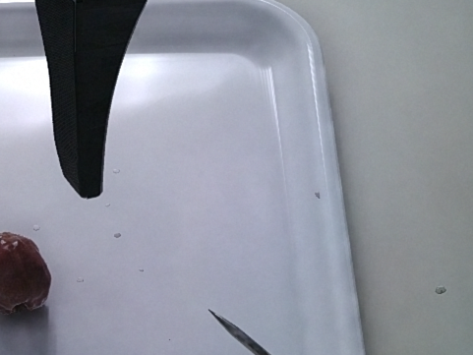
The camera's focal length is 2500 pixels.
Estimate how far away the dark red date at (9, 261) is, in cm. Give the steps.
Actual size ≈ 2.6 cm
Endpoints: (5, 232), (18, 310)
Size in the image = √((18 − 5)² + (310 − 232)²) = 79 px
Depth = focal length × actual size / size in the image = 2500 × 2.6 / 79 = 82.3 cm
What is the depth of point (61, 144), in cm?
75.2
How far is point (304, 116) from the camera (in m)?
0.835
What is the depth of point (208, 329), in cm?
78.3
